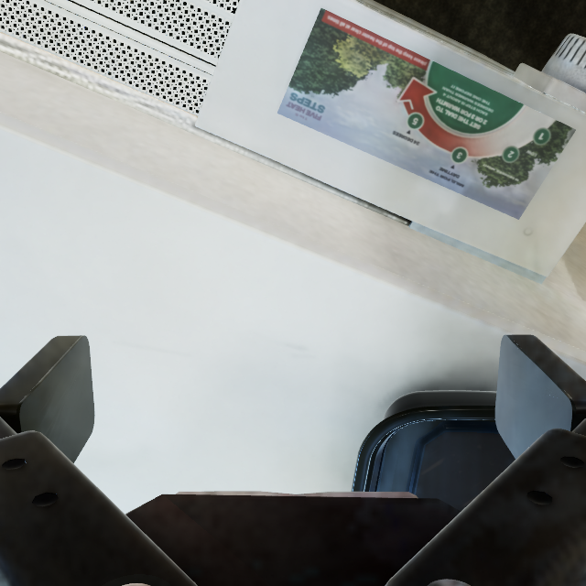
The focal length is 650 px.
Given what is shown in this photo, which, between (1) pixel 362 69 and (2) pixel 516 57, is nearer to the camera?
(1) pixel 362 69

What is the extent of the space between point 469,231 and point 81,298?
30.3 centimetres

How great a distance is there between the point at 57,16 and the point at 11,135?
18.4cm

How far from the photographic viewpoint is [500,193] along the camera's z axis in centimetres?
49.4

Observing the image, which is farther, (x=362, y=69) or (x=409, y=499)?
(x=362, y=69)

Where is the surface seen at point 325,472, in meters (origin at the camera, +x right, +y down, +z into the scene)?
(0.020, 0.110, 0.401)

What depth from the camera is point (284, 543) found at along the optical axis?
0.221ft

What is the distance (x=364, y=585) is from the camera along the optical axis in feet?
0.201

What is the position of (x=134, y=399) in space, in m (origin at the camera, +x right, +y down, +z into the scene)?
(-0.092, 0.062, 0.377)

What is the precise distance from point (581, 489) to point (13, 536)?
2.14 inches

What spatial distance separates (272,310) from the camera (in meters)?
0.350

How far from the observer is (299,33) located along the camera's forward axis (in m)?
0.443

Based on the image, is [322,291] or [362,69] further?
[362,69]

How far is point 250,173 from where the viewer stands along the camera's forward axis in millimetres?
458

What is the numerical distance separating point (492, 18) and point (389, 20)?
65.4cm

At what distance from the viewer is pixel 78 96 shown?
1.451ft

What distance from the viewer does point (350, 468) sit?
1.311ft
